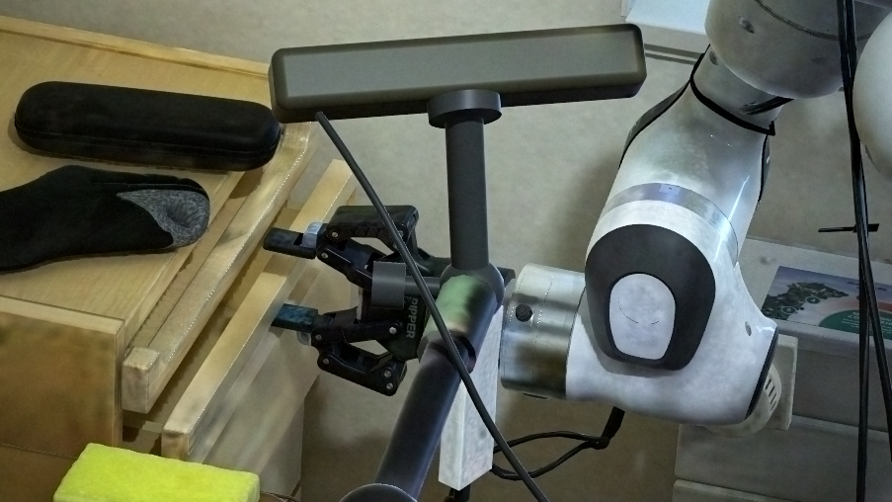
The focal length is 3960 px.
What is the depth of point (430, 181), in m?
3.010
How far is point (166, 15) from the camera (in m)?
3.005
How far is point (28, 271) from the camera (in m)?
2.621
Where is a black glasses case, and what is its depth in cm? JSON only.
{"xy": [90, 119], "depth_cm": 273.2}
